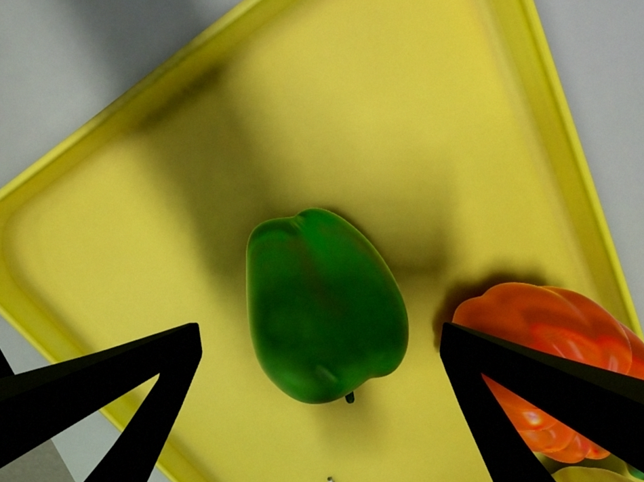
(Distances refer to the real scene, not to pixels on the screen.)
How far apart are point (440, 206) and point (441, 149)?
30 millimetres

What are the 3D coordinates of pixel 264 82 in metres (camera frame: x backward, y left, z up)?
(-0.122, 0.028, 0.078)

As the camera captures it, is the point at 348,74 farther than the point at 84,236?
No

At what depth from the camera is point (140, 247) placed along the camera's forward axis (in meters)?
0.146

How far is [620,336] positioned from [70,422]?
0.175 m

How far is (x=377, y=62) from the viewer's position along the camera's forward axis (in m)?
0.119

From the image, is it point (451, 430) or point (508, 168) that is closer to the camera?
point (508, 168)

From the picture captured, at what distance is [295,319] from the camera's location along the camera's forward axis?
94 millimetres

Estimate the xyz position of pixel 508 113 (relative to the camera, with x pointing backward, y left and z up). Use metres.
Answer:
(-0.125, -0.095, 0.065)

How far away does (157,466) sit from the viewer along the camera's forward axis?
0.552 ft

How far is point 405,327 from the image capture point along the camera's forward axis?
0.108 metres

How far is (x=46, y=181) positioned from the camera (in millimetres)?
129

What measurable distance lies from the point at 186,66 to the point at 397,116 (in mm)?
101

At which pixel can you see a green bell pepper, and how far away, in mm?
(354, 336), 99 mm

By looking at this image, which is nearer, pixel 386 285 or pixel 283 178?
pixel 386 285

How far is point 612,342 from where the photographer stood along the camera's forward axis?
0.100 metres

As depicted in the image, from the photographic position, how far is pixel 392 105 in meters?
0.124

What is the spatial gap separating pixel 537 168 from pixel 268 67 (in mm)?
149
